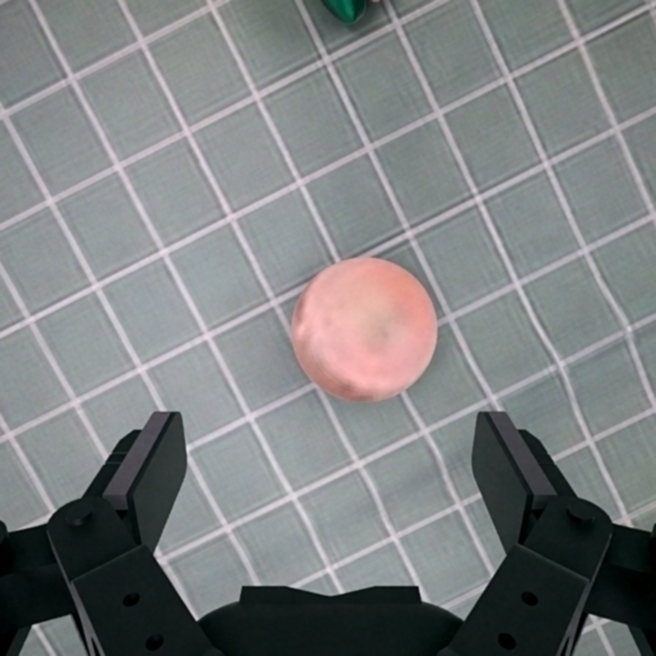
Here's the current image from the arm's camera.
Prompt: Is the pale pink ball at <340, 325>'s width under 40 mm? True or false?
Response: False.

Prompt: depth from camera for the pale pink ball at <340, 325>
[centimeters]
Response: Around 19.4 cm.

